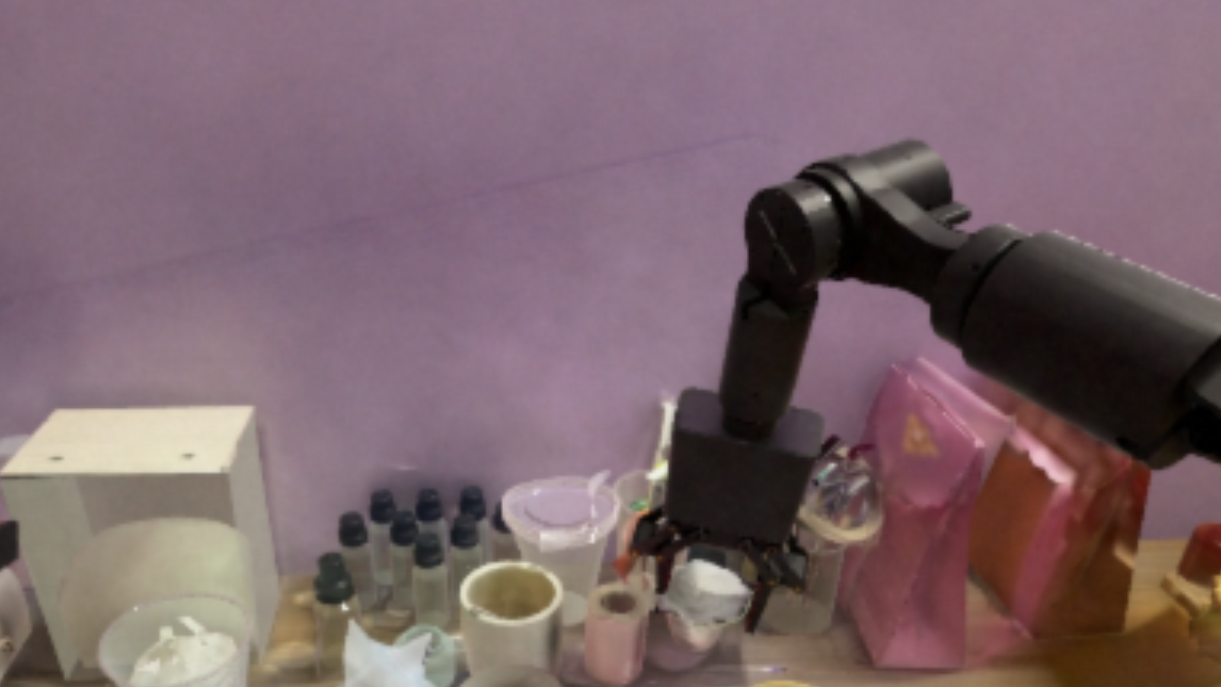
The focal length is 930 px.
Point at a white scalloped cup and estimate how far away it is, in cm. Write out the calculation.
Location: (688, 608)
Edges: (671, 629), (728, 572)
Apparent size = sqrt((728 - 671)^2 + (629 - 572)^2) = 81 px
Real size ≈ 6.6 cm
Depth = focal length * real size / apparent size = 930 * 6.6 / 81 = 75.8 cm
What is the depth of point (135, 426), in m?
0.709
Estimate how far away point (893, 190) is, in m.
0.488
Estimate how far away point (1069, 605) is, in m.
0.801
